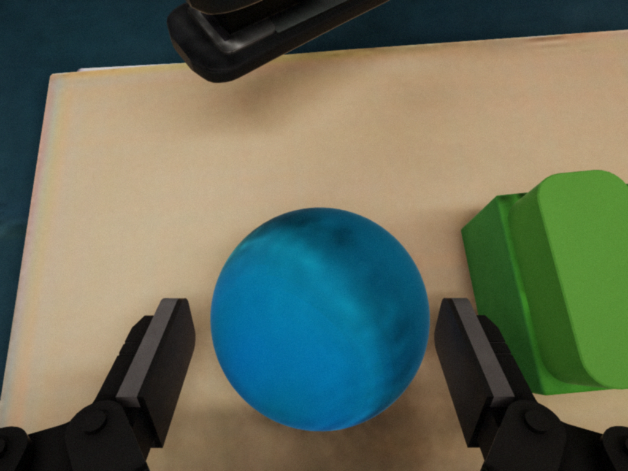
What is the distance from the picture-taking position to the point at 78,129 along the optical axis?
0.618 ft

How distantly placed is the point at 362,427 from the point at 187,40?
0.475 ft

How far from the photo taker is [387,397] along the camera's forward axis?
0.346 ft

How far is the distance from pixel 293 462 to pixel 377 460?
0.030 m

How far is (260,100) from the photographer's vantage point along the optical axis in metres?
0.191

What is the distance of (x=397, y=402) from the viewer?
15.0cm

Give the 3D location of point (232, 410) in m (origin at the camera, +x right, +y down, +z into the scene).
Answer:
(-0.031, 0.065, 0.150)

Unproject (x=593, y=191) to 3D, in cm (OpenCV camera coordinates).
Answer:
(7.8, -1.2, 11.2)

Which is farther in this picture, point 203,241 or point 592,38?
point 592,38

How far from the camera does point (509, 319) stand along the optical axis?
132 mm

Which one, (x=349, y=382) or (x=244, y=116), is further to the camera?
(x=244, y=116)

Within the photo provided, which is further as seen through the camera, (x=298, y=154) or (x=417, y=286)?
(x=298, y=154)

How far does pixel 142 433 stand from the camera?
0.098 meters

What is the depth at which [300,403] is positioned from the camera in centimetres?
9.9

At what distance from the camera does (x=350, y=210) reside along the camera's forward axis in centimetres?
17.3

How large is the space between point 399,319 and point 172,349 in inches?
2.52

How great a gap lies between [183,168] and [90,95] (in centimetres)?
6.3

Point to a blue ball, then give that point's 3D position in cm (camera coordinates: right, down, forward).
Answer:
(313, 300), at (0.0, 1.5, 9.6)
